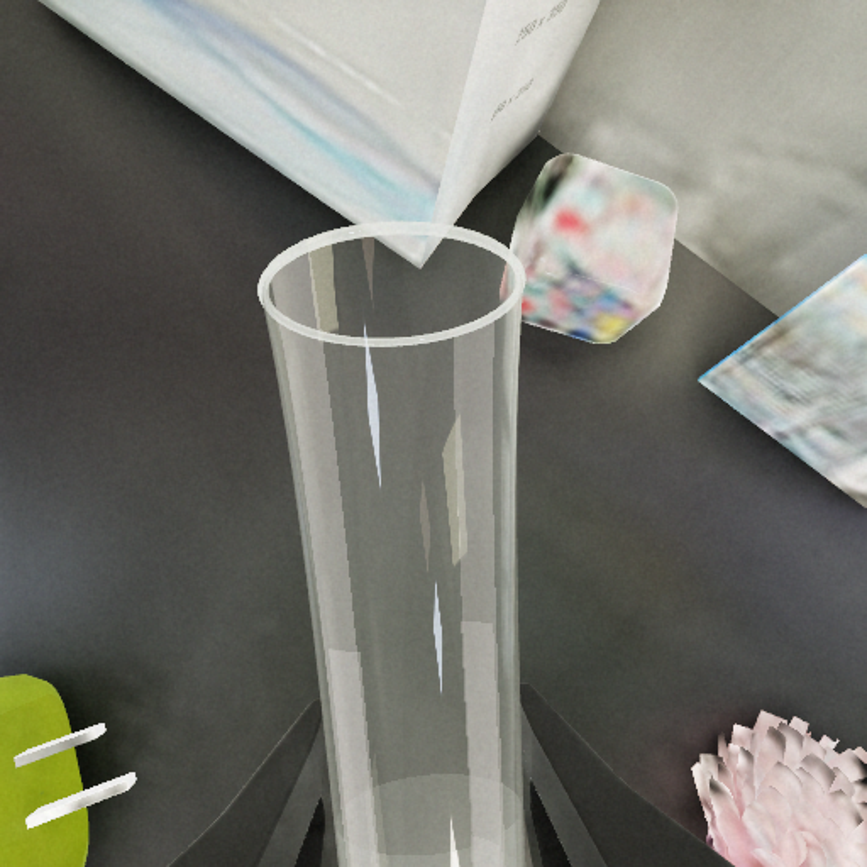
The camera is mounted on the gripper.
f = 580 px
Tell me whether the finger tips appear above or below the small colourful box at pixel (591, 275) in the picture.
below
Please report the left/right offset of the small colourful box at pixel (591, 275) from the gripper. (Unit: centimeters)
5.6 cm right
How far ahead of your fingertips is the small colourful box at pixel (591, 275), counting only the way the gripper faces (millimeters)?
approx. 100 mm
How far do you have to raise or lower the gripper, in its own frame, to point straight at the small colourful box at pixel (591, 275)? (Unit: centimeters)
6.9 cm up
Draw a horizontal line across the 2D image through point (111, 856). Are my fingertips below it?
no
